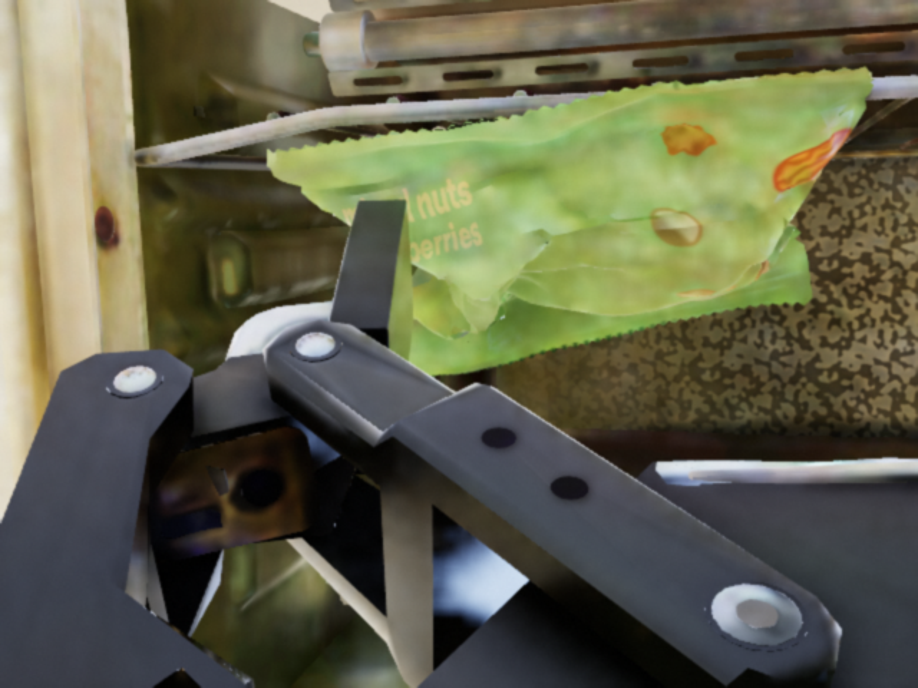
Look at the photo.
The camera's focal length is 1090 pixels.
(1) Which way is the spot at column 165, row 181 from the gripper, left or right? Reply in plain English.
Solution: The spot at column 165, row 181? left.
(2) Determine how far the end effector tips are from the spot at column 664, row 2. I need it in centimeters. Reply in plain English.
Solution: Distance is 10 cm.
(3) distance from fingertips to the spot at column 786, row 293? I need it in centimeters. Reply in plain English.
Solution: approx 5 cm
